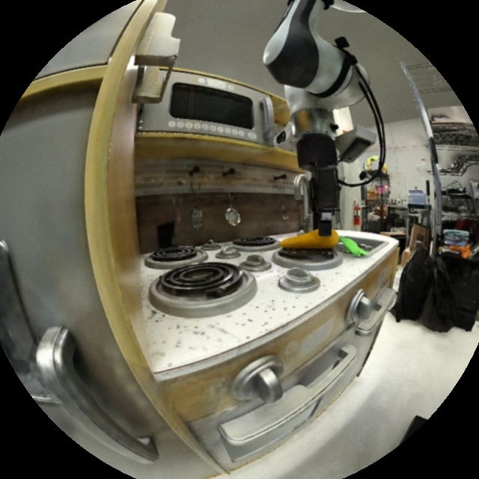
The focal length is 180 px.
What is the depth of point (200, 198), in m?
0.47
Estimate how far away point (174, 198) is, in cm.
43.8
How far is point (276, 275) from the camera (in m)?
0.25
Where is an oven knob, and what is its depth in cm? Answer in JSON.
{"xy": [269, 391], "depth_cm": 10.4}
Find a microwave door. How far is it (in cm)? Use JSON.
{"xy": [206, 117], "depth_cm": 30.7}
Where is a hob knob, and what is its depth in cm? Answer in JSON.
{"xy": [293, 277], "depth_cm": 20.5}
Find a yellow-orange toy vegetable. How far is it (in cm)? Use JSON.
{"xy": [310, 236], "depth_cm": 30.3}
